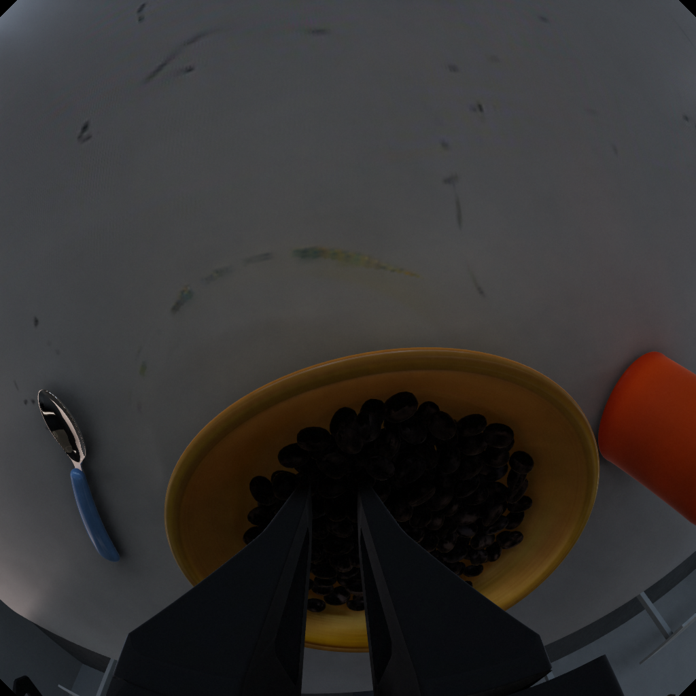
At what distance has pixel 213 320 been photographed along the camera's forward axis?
0.116 meters

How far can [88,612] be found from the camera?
192mm

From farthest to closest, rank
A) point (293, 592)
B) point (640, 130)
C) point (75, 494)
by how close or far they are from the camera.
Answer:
1. point (75, 494)
2. point (640, 130)
3. point (293, 592)

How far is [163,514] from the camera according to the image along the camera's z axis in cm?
14.3

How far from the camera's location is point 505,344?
0.403ft

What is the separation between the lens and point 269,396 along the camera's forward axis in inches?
2.76

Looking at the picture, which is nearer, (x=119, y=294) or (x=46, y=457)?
(x=119, y=294)

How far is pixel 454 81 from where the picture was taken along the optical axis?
0.304 feet

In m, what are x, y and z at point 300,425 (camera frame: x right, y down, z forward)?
(-0.016, 0.026, 0.106)

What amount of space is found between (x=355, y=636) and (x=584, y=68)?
29.1cm

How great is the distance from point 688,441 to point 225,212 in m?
0.206

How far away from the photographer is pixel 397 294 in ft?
0.380

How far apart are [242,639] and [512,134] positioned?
161 millimetres

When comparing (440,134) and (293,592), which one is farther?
(440,134)

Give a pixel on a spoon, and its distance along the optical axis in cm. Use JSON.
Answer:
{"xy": [66, 432], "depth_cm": 12.5}

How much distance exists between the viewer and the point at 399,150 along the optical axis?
3.98 inches

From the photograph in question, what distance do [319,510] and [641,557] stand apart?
0.370 metres

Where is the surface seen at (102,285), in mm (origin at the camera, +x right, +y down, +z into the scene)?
(-101, -26, 109)
